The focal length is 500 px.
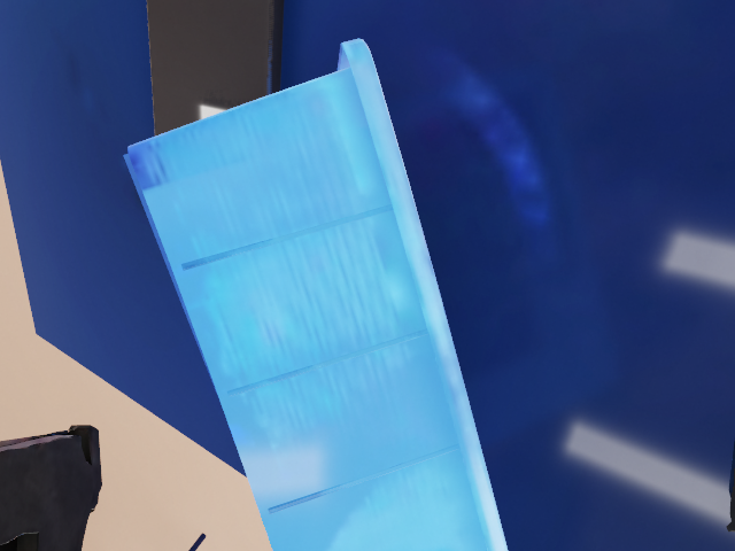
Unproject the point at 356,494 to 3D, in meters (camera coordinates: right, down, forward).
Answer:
(-0.002, 0.048, 0.110)

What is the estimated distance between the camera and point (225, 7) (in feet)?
0.607

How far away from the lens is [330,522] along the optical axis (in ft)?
0.361

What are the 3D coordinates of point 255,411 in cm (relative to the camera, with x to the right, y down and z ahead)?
(-2.4, 2.9, 10.5)

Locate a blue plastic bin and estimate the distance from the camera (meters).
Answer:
[317, 271], 0.102 meters

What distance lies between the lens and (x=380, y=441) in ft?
0.356

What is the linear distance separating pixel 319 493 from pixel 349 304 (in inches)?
1.66

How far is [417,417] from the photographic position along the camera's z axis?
109 millimetres

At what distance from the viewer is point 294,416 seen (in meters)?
0.106

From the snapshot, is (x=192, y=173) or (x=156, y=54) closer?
(x=192, y=173)

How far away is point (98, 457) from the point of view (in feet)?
0.219

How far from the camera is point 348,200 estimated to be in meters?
0.100

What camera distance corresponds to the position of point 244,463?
0.106 meters

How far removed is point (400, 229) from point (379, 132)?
0.019 metres

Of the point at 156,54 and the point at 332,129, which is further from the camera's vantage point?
the point at 156,54

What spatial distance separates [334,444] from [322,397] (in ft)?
0.036
